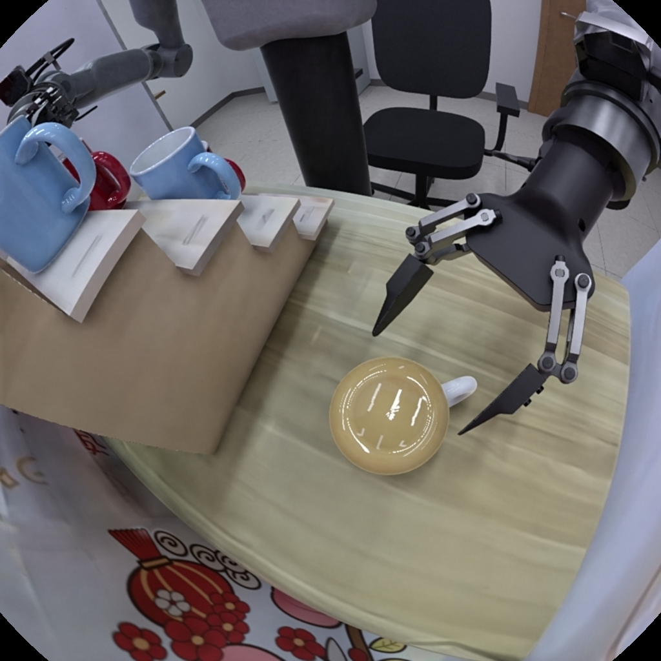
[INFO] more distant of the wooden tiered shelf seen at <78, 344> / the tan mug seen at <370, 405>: tan mug
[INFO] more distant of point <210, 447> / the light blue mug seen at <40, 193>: point <210, 447>
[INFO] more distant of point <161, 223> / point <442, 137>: point <442, 137>
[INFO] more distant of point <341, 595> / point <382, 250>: point <382, 250>
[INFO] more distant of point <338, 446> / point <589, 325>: point <589, 325>
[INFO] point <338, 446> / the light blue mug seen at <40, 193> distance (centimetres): 26.3
